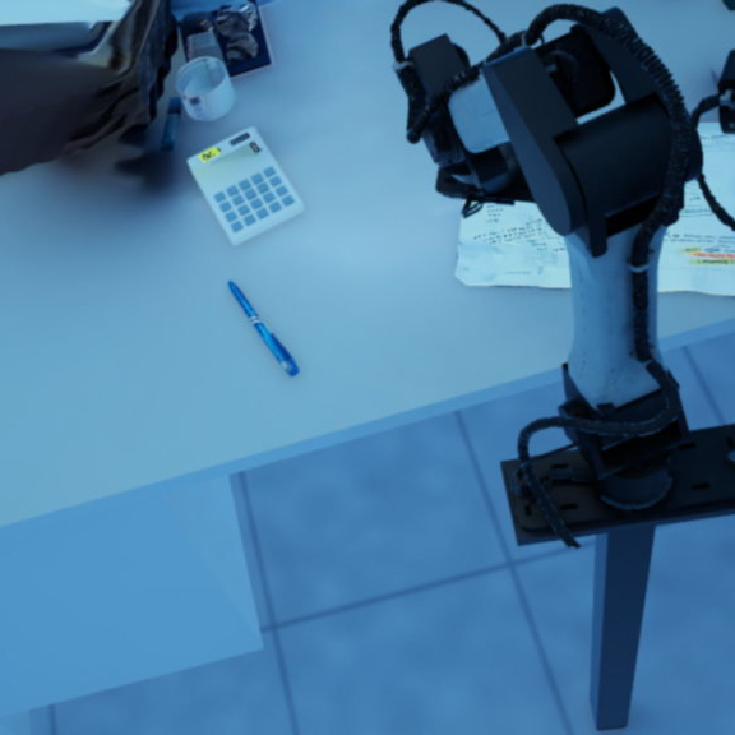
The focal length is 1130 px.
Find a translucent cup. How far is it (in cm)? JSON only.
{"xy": [195, 79], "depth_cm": 142.4}
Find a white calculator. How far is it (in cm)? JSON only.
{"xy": [240, 209], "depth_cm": 129.1}
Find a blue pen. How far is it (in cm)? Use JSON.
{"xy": [278, 348], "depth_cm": 118.0}
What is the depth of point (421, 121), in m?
0.95
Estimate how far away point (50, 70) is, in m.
1.37
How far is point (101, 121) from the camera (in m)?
1.40
